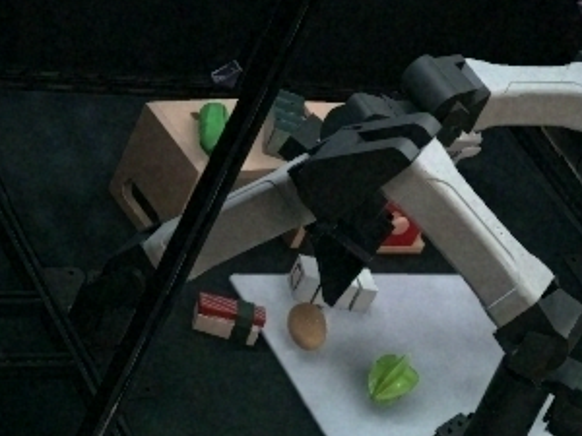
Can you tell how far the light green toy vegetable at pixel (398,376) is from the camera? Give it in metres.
Depth: 2.76 m.
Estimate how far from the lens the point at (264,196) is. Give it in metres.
I'd say 2.49 m.
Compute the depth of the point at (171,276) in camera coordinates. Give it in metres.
The depth is 2.14 m.
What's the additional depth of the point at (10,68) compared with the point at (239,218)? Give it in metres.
Roughly 0.46 m farther from the camera.
